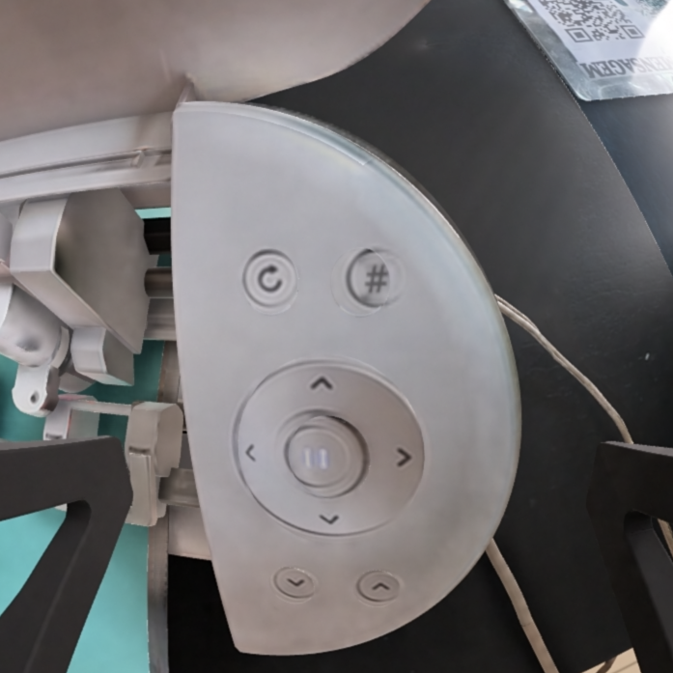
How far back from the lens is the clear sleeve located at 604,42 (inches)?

~9.0 inches.

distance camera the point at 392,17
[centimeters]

~7.6 centimeters.

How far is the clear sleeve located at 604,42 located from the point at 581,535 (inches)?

~11.7 inches.

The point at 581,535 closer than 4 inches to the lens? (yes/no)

No.

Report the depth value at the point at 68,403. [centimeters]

~13.1 centimeters.

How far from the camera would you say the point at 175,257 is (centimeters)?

~8.7 centimeters.

